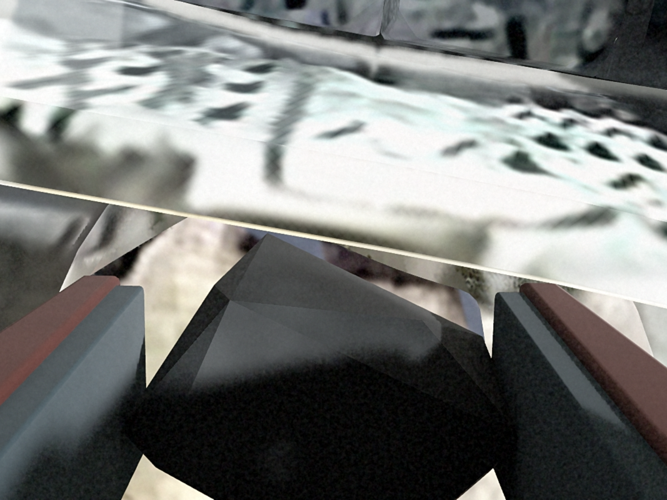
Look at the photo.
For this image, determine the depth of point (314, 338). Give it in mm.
The camera is 91 millimeters from point (314, 338).

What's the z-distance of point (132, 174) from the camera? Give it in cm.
The camera is 21.1 centimeters from point (132, 174).

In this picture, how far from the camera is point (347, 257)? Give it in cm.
About 32.3 centimeters.

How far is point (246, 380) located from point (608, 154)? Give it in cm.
My estimate is 21.3 centimeters.

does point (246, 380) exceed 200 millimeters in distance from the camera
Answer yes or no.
No.

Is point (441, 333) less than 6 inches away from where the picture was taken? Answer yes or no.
Yes.

